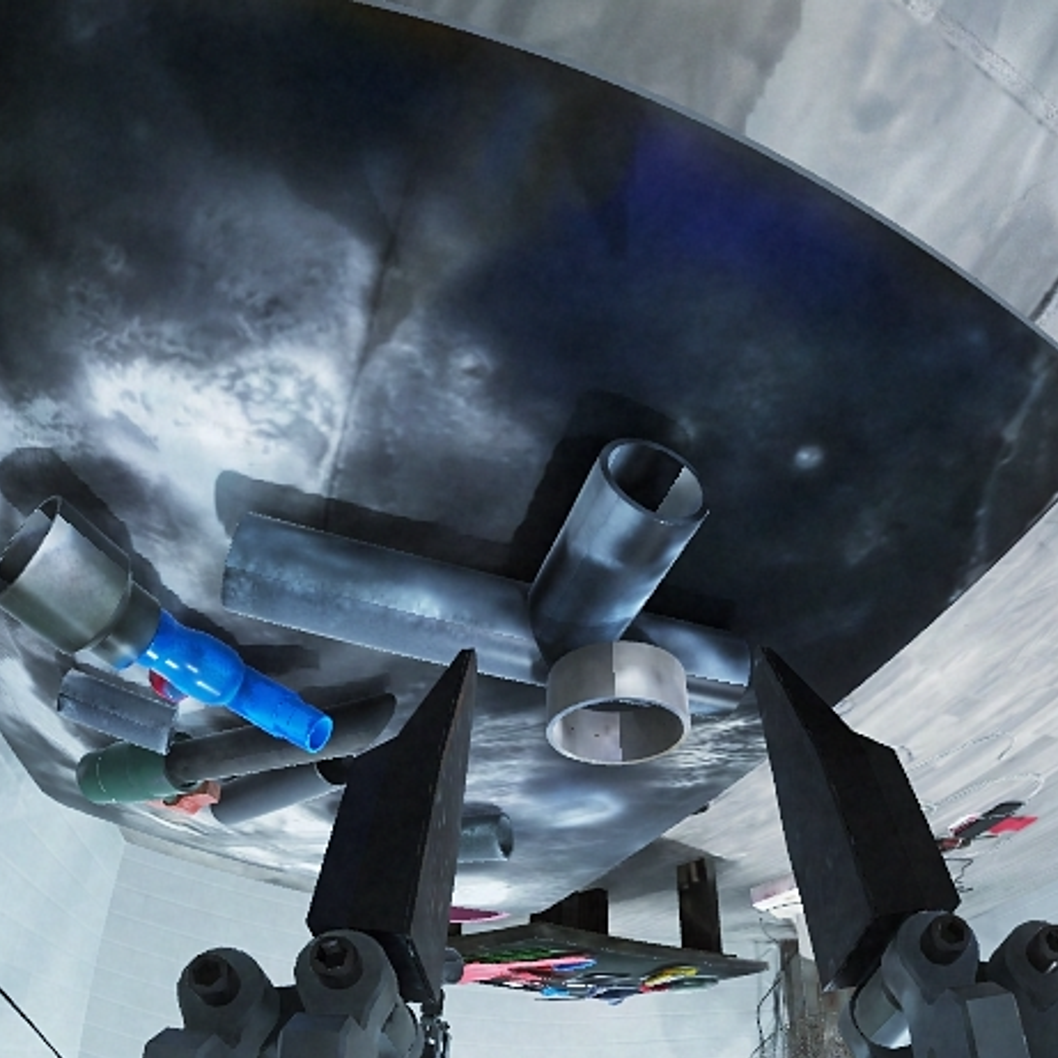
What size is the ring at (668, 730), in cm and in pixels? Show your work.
Physical span ≈ 4.2 cm
Opposite edges: (546, 702), (688, 702)
Apparent span = 688 - 546 = 142 px
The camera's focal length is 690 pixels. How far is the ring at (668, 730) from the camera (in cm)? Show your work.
Depth = focal length × physical span / apparent span = 690 × 4.2 / 142 = 20.4 cm
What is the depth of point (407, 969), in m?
0.067
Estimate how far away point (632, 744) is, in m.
0.220
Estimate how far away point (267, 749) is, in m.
0.284
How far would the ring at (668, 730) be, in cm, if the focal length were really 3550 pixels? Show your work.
Depth = focal length × physical span / apparent span = 3550 × 4.2 / 142 = 105.0 cm
